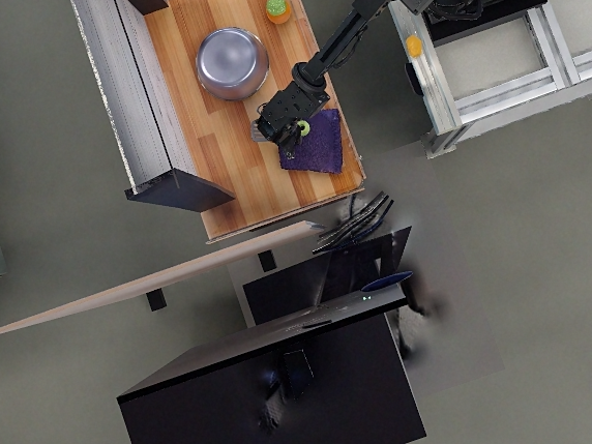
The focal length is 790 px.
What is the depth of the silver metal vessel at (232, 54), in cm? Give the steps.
Physical size: about 11.7 cm
Edges: (232, 27), (232, 101)
Size in pixels = 101 - 27 = 74 px
Distance = focal length * physical size / size in pixels = 790 * 11.7 / 74 = 124.9 cm
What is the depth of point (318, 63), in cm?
98.1
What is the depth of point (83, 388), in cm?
177.9
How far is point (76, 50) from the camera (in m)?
1.819
